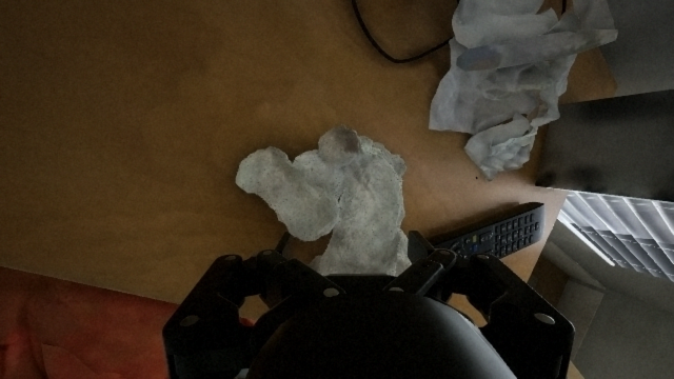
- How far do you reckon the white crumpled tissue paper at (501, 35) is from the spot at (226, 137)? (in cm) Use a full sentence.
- Between the white crumpled tissue paper at (501, 35) and the spot at (226, 137), the distance is 22.8 cm.
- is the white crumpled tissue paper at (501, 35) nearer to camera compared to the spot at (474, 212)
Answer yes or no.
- yes
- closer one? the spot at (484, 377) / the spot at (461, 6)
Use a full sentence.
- Of the two, the spot at (484, 377) and the spot at (461, 6), the one nearest the camera is the spot at (484, 377).
